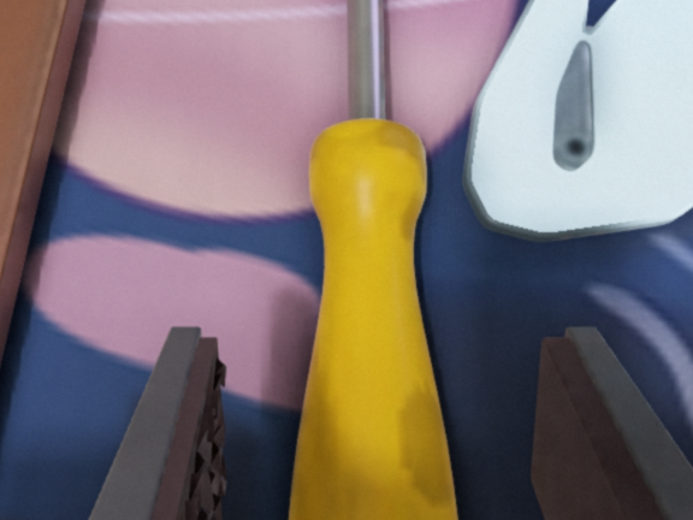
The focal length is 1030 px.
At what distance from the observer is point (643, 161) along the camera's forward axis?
0.185 m

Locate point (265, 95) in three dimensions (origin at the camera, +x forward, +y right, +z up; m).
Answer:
(0.185, -0.015, 0.030)

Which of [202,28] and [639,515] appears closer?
[639,515]

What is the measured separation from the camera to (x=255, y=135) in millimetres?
184

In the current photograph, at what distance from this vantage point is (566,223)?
0.594ft

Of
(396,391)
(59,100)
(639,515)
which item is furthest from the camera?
(59,100)

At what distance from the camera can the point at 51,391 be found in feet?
0.557

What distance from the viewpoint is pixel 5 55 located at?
0.547ft

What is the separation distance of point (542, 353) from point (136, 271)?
81mm

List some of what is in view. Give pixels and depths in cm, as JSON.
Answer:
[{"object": "long yellow screwdriver", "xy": [378, 449], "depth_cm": 15.2}]

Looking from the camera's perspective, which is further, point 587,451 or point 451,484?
point 451,484

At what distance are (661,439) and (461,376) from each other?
0.081 m

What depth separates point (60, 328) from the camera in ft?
0.566

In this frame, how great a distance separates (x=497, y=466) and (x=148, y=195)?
75 mm

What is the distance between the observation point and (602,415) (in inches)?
4.04

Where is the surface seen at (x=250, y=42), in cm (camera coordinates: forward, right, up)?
(18.8, -1.7, 4.0)

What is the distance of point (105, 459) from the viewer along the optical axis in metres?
0.168
